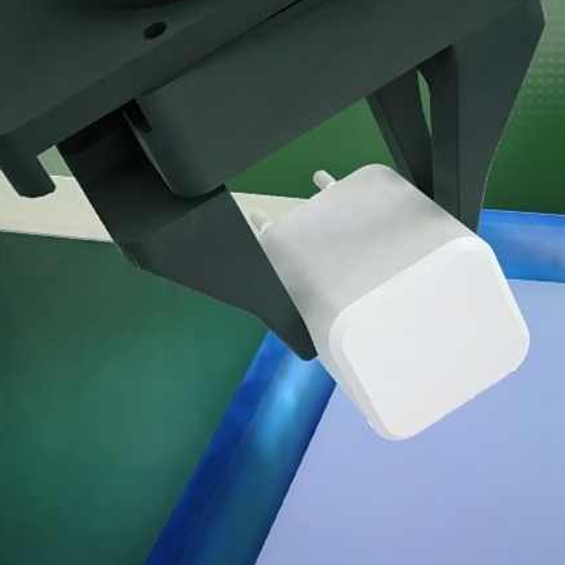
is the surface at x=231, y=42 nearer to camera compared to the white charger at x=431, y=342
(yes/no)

Yes

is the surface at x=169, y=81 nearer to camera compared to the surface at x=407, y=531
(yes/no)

Yes

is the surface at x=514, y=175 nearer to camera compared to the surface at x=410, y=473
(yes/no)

No

